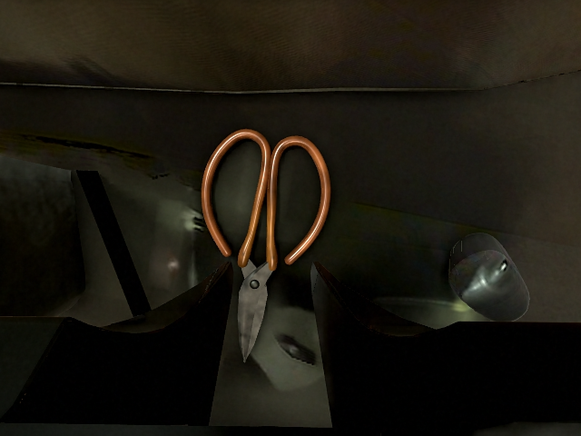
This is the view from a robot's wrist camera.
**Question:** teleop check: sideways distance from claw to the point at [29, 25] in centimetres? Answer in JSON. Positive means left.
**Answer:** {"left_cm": 14.0}

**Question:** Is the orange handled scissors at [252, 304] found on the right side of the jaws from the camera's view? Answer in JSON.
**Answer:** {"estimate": false}

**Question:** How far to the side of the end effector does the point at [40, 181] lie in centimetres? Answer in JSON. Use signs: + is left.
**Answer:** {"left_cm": 14.4}

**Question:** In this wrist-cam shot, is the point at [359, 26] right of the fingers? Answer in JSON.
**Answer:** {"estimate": true}

